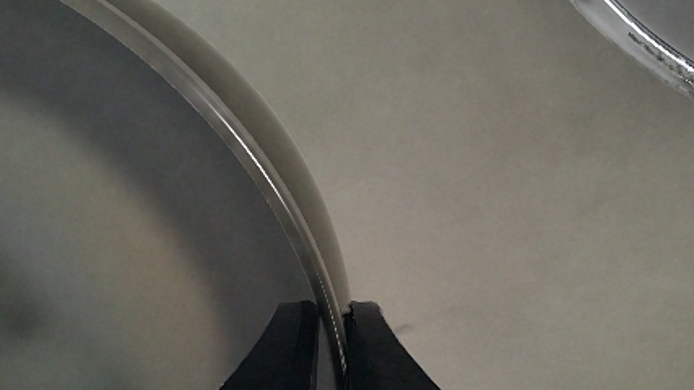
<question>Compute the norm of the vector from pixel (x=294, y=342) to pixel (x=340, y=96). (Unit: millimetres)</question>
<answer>approx. 149 mm</answer>
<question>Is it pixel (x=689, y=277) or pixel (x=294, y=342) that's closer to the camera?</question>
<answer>pixel (x=294, y=342)</answer>
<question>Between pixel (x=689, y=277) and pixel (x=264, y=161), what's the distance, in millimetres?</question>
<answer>approx. 209 mm</answer>
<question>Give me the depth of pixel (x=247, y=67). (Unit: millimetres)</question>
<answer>approx. 229 mm</answer>
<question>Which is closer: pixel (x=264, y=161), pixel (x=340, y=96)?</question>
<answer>pixel (x=264, y=161)</answer>
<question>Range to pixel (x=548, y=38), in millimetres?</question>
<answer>approx. 210 mm</answer>
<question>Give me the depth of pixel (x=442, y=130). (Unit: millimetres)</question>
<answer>approx. 227 mm</answer>
